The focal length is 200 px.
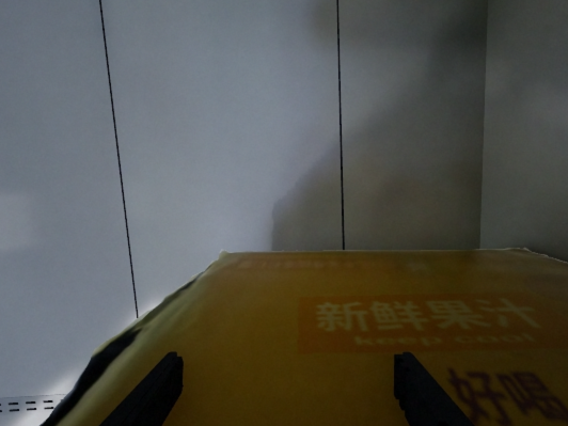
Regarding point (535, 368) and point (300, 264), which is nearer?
point (535, 368)

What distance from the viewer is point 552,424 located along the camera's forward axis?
62 millimetres

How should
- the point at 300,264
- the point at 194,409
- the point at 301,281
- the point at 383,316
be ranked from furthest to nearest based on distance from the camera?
the point at 300,264, the point at 301,281, the point at 383,316, the point at 194,409

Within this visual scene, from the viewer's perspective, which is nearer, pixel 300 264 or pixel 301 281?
pixel 301 281

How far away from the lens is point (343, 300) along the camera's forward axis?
0.438 ft

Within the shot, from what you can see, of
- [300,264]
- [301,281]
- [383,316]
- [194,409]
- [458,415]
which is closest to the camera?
[458,415]

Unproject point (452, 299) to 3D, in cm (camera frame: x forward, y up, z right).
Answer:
(12.9, -6.4, 11.8)

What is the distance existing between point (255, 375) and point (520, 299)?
0.590ft

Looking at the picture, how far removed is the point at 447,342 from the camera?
9.7 centimetres

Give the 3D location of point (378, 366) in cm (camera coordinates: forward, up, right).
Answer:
(8.6, -7.2, 4.4)

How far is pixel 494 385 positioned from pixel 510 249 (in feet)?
0.727

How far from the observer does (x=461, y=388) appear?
2.97 inches

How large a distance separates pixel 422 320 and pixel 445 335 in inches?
0.49

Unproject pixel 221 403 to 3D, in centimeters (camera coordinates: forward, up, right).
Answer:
(7.7, -7.5, -2.3)

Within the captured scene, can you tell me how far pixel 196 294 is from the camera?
0.149 m

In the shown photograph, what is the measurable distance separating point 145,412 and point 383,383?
0.279 ft

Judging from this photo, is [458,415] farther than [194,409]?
No

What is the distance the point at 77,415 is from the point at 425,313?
16.9 centimetres

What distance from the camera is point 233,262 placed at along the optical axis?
200 mm

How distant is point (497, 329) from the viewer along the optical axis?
10.3cm

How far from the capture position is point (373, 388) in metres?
0.078

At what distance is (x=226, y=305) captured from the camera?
0.439ft

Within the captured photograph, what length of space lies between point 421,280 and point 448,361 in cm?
7.7
